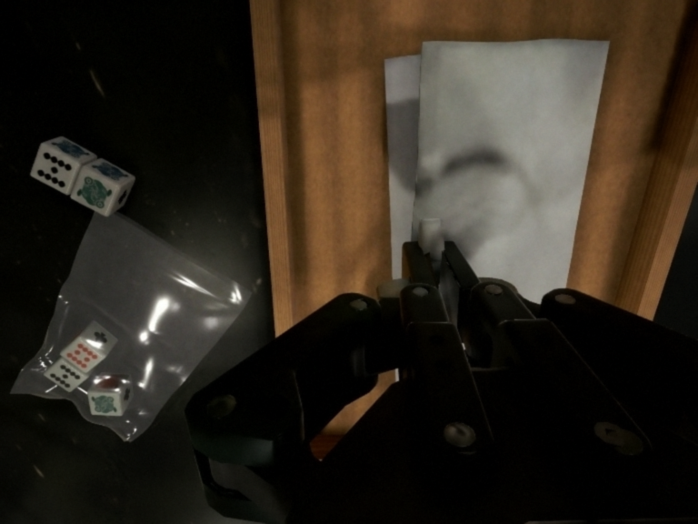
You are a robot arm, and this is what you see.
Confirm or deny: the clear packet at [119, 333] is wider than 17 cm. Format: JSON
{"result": false}
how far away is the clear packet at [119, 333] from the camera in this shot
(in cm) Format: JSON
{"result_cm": 21}
